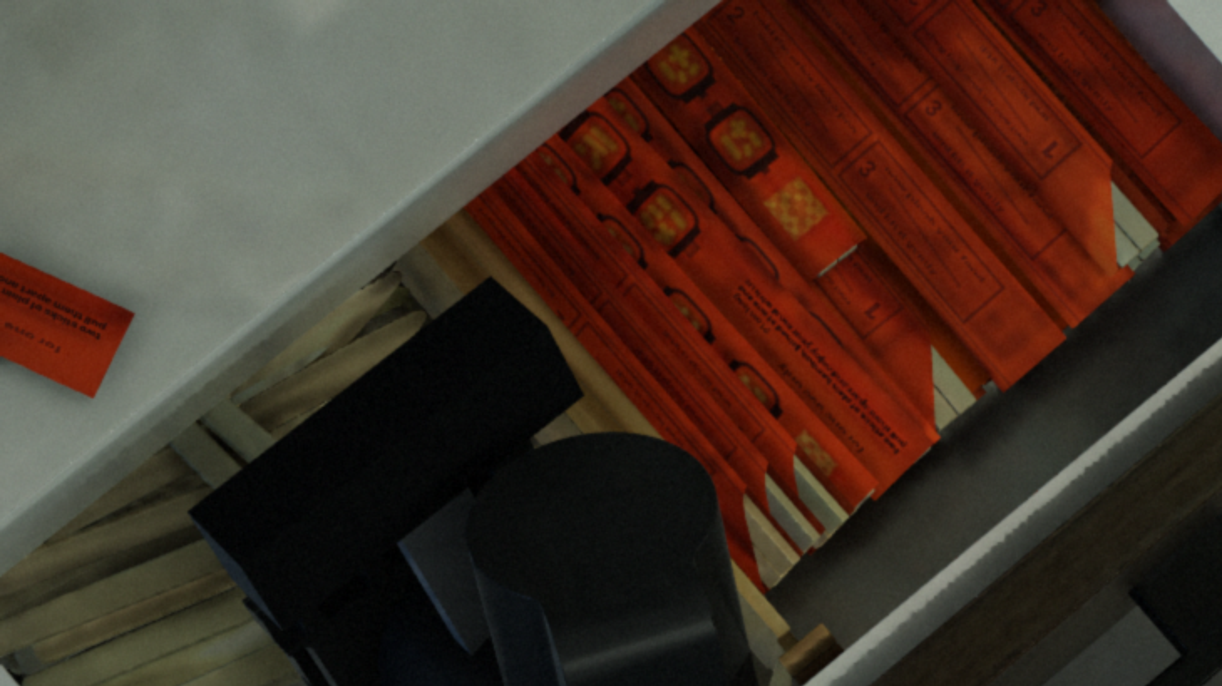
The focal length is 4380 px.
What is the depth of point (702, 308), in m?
1.21
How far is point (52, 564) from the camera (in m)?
1.19
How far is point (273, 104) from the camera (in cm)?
108.5
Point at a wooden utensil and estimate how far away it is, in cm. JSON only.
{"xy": [37, 626], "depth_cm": 118.9}
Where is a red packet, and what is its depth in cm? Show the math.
Location: (84, 335)
Endpoints: (28, 368), (68, 283)
Size in the image = √((68 - 28)² + (368 - 283)²) = 94 px
Actual size ≈ 2.3 cm
Distance from the camera = focal length × actual size / size in the image = 4380 × 2.3 / 94 = 107.2 cm
